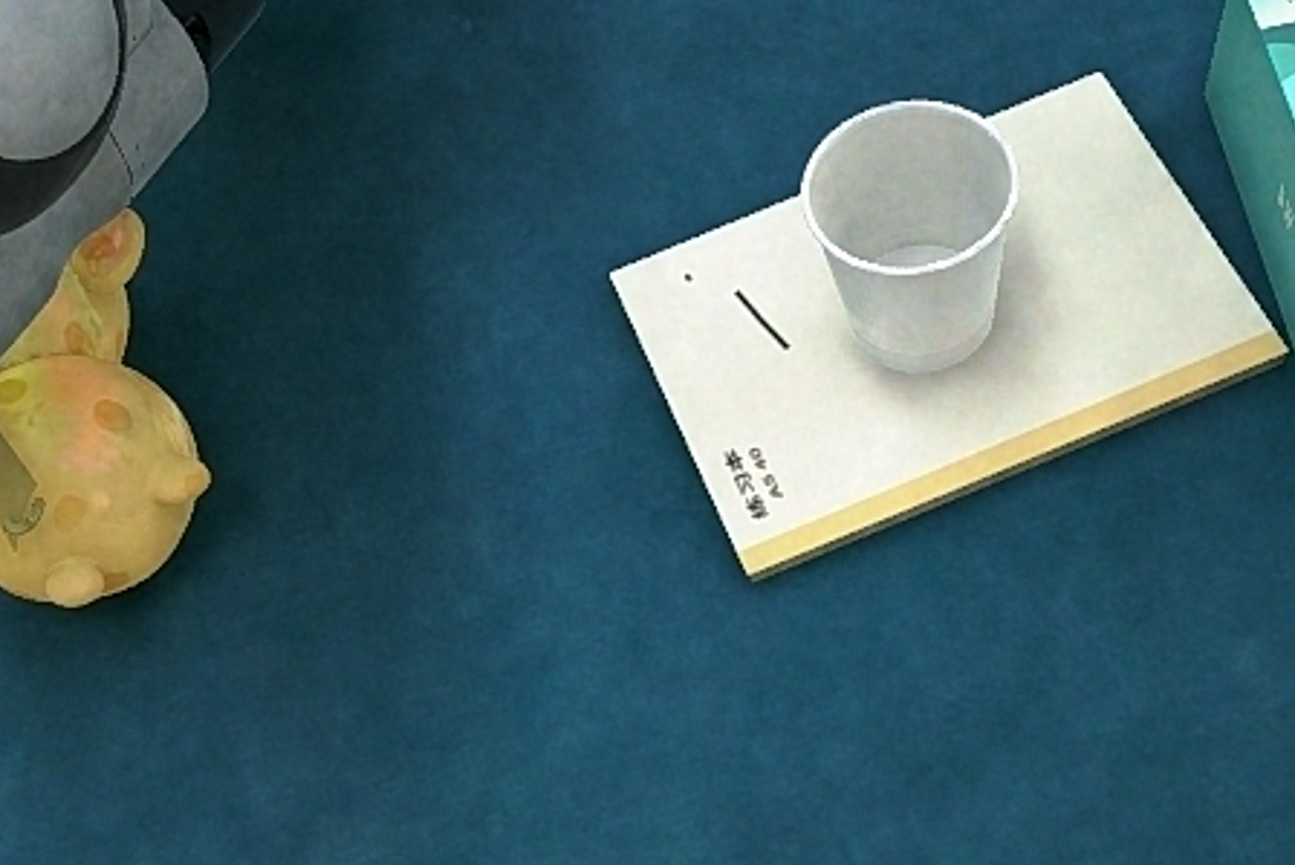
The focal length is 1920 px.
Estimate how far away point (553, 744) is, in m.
0.67
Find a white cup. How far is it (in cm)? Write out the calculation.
Position in the image: (920, 241)
Opposite edges: (874, 361), (928, 101)
Span in the image = √((928 - 874)² + (361 - 101)²) = 266 px
Physical span ≈ 9.6 cm
Distance from the camera = focal length · physical span / span in the image = 1920 · 9.6 / 266 = 69.3 cm
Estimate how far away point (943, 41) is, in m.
0.79
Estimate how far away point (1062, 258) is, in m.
0.71
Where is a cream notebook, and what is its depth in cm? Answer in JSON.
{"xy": [1105, 331], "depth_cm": 69.4}
